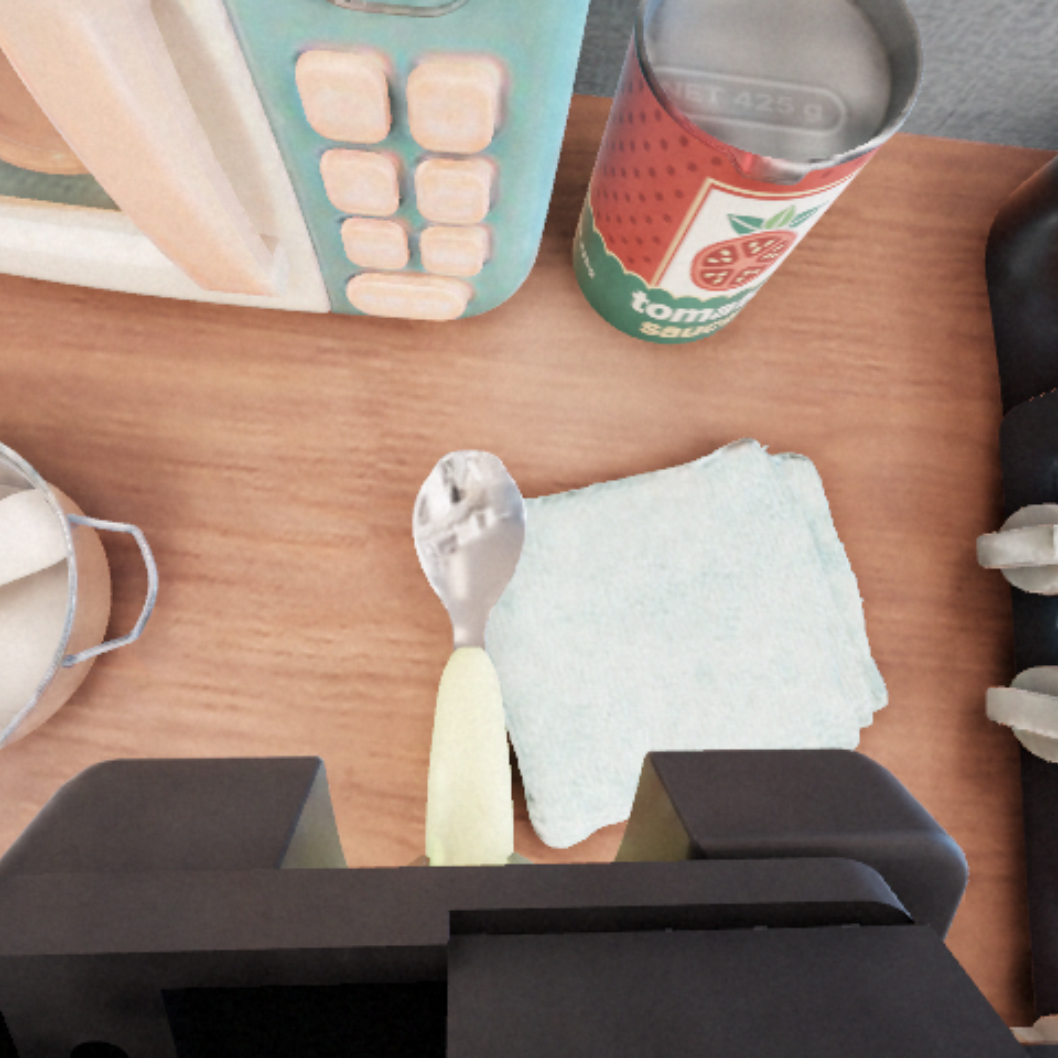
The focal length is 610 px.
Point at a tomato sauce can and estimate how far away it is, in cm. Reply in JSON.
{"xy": [706, 137], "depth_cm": 13.1}
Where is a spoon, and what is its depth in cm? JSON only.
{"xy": [474, 757], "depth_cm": 14.4}
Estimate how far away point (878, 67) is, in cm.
14.5
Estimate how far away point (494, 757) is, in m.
0.146
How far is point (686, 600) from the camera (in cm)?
18.4
